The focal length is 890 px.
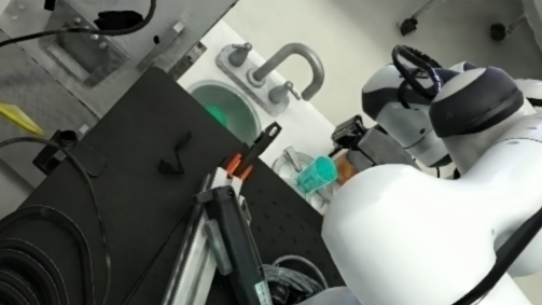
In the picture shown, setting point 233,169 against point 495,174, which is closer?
point 495,174

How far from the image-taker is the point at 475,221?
70.3 cm

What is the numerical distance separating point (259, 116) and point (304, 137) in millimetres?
100

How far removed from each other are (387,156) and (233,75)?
1.081 feet

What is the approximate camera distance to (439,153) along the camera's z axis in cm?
135.3

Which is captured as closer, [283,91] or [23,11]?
[23,11]

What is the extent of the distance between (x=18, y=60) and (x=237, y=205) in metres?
0.654

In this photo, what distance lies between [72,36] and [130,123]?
381 millimetres

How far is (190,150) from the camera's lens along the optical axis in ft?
3.805

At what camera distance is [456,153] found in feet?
3.215

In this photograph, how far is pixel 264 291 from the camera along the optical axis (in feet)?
3.405

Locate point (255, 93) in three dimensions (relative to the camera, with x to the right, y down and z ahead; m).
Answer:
(-0.027, -0.107, 1.608)

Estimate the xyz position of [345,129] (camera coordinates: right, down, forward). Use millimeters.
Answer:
(131, -40, 1560)

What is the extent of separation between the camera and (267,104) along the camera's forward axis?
63.50 inches

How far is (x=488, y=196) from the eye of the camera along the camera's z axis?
0.730 m

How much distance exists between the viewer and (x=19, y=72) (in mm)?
1533

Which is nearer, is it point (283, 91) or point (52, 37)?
point (52, 37)
